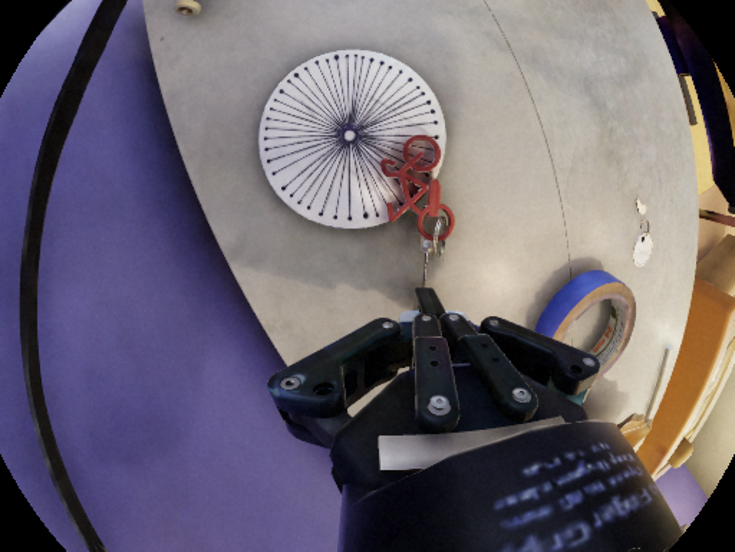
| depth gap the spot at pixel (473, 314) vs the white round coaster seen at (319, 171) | 4 cm |
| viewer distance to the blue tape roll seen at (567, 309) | 16 cm |
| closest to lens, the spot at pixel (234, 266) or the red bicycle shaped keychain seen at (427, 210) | the red bicycle shaped keychain seen at (427, 210) |
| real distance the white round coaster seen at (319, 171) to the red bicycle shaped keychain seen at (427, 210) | 6 cm |
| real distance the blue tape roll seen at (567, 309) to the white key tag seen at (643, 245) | 11 cm |
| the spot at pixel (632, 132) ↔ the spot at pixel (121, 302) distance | 35 cm |
